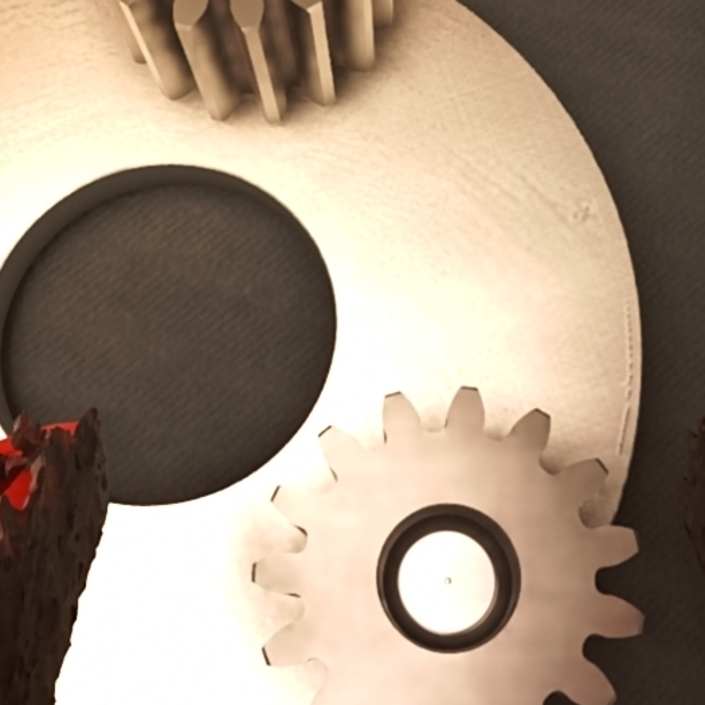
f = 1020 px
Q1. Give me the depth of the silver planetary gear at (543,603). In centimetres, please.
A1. The camera is 10.9 centimetres from the silver planetary gear at (543,603).

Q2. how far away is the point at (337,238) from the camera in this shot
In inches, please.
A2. It's about 5.8 inches away.

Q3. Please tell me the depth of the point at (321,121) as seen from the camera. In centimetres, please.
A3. Roughly 15.3 centimetres from the viewpoint.

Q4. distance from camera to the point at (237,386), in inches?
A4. The camera is 6.0 inches from the point at (237,386).

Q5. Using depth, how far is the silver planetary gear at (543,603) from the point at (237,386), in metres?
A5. It's about 0.061 metres.

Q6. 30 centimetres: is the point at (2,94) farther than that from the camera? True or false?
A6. false

